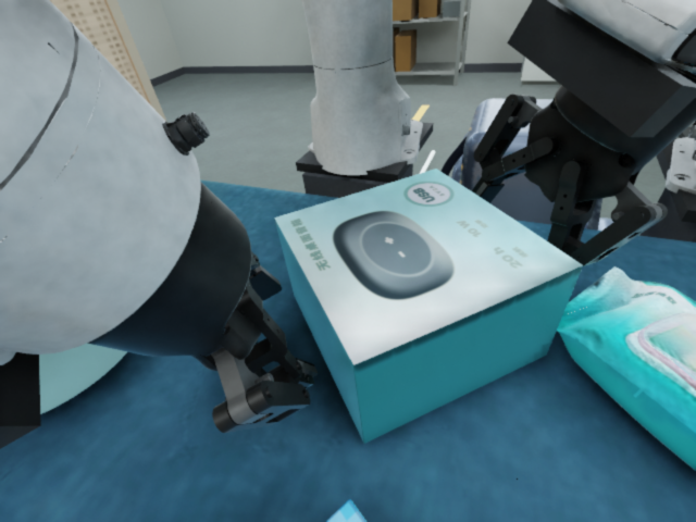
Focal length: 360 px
| the teal box at (402,295) depth estimate | 9 inches |
| depth to pixel (166,303) | 5 inches |
| pixel (455,226) ↔ the teal box at (402,295) distance | 3 inches |
| d(pixel (502,518), pixel (401,488)) | 2 inches |
